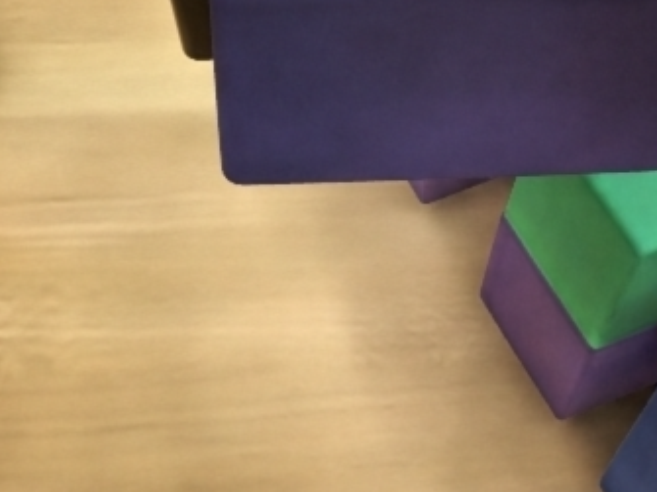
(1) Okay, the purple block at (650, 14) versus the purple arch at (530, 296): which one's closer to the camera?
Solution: The purple block
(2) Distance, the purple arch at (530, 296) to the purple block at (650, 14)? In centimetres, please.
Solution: Around 13.4 cm
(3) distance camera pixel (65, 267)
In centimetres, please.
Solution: Around 29.7 cm
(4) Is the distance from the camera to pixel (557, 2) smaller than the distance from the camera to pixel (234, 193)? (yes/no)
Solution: Yes
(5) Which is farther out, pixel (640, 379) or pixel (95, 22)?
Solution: Pixel (95, 22)
